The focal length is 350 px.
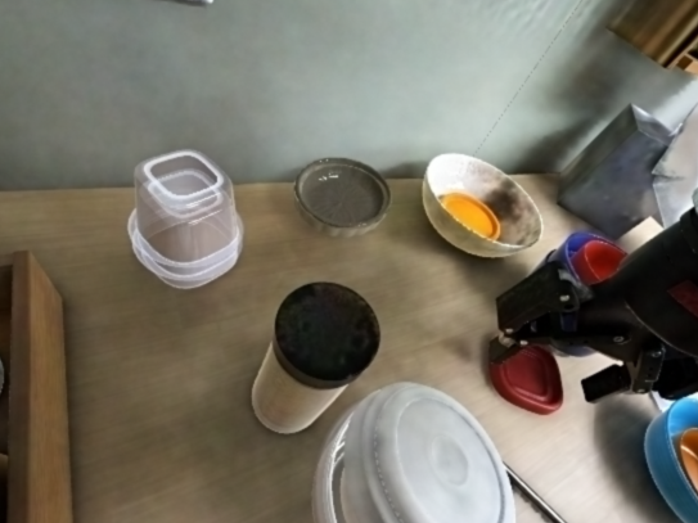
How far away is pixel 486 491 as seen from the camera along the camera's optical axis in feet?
0.521

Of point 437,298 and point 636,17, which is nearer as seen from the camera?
point 437,298

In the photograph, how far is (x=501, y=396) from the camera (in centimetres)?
28.4

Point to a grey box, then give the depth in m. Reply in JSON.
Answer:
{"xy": [606, 189], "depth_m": 0.473}

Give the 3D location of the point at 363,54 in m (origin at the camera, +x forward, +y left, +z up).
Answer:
(0.296, -0.012, 0.174)

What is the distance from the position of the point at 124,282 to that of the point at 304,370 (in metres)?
0.181

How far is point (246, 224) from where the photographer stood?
317mm

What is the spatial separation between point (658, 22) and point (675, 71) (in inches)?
10.20

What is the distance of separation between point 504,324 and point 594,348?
2.61 inches

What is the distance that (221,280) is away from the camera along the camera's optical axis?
0.276 meters

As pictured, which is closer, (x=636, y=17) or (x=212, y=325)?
(x=212, y=325)

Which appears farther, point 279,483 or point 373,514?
point 279,483

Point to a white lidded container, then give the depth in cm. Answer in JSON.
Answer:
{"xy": [418, 494], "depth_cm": 14.1}

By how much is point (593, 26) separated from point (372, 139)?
0.272 meters

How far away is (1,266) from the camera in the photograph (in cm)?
18.7

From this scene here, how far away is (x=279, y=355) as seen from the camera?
5.92 inches

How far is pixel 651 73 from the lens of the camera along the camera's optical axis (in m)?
0.494

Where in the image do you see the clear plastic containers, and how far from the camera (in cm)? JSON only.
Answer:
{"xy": [169, 203], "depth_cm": 20.7}

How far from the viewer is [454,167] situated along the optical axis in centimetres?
42.0

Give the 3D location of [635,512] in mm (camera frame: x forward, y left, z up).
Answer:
(257, -224, -197)

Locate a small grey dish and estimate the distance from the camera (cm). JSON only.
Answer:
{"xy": [357, 198], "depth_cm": 37.3}
